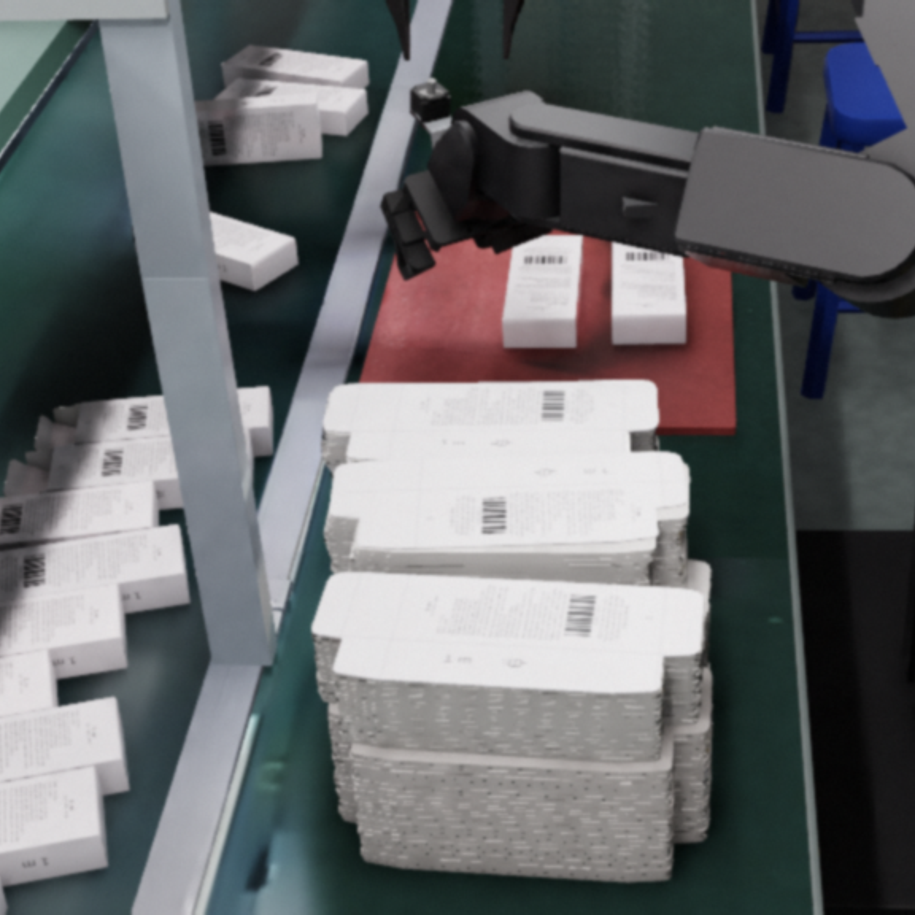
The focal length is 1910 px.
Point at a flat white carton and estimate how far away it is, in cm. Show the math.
Pixel: (606, 648)
Endpoints: (313, 624), (700, 643)
Apparent size = √((700 - 313)² + (643 - 624)²) = 387 px
Physical size ≈ 22.6 cm
Depth = focal length × physical size / apparent size = 1910 × 22.6 / 387 = 111.5 cm
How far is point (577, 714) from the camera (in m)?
1.07
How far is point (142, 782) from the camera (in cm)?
123.1
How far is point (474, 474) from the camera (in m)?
1.24
